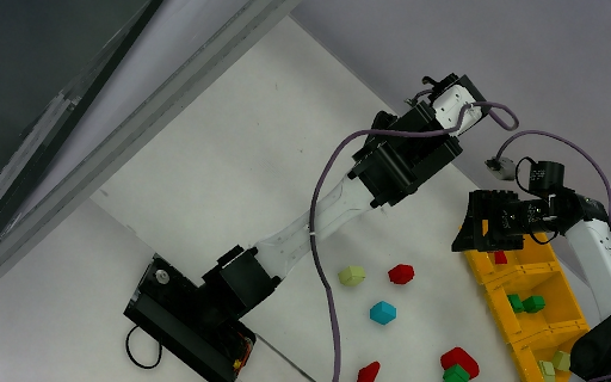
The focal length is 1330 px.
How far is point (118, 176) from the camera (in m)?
2.040
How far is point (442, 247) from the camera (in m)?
2.480
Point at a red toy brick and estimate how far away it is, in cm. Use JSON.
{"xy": [372, 370], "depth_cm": 213.8}
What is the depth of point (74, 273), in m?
1.884
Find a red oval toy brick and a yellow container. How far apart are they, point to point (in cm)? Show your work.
Red oval toy brick: pixel (471, 365), depth ≈ 231.0 cm
Yellow container: pixel (562, 306), depth ≈ 254.4 cm
Gap across the image ≈ 21.9 cm
Depth gap = 254.4 - 231.0 = 23.4 cm
Total distance = √(gap across the image² + depth gap²) = √(21.9² + 23.4²) = 32.0 cm
